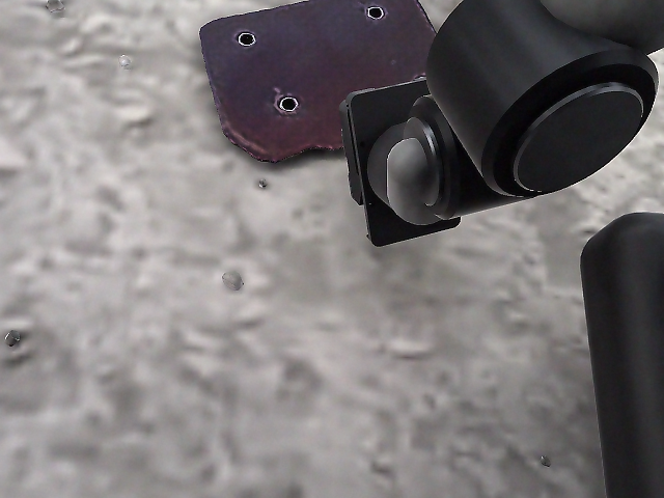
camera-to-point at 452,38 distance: 20.0 centimetres
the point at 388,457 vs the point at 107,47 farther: the point at 107,47
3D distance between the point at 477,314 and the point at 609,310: 10.7 centimetres
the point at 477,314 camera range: 41.9 centimetres
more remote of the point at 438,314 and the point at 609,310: the point at 438,314
